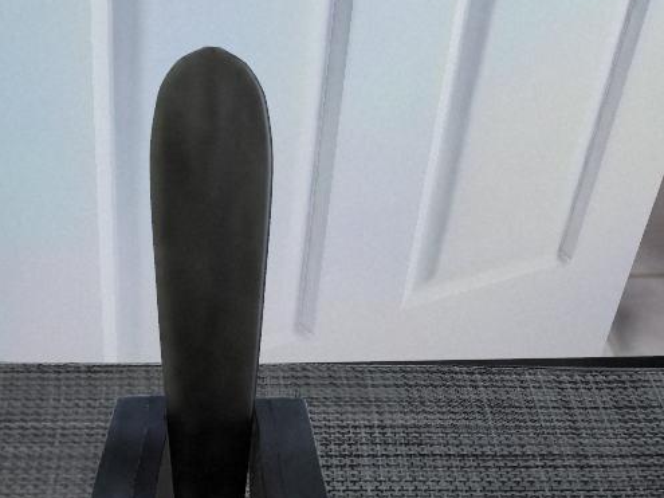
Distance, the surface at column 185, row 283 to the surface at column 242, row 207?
0.4 in.
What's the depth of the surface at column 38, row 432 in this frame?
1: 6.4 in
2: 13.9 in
2
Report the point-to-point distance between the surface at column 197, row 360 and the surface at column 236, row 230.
0.7 in.
